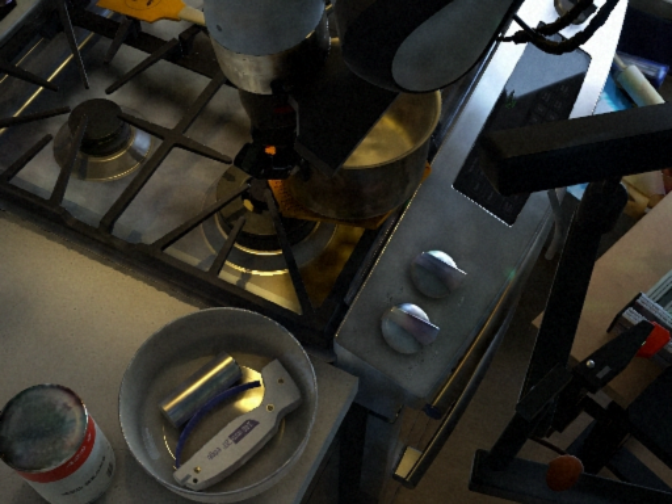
What's the end-to-end length of the silver metal cylinder? Round it. Around 8 cm
For my lab report, what is the width of the silver metal cylinder? Round it. Around 3 cm
In this image, is the range knob at x=441, y=269 narrower than 10 cm? Yes
How far into the scene is the knife sharpener, counting from the camera? Round it. Around 76 cm
Quick check: how far is the silver metal cylinder at x=188, y=394 from the range knob at x=441, y=269? Round it. Around 28 cm
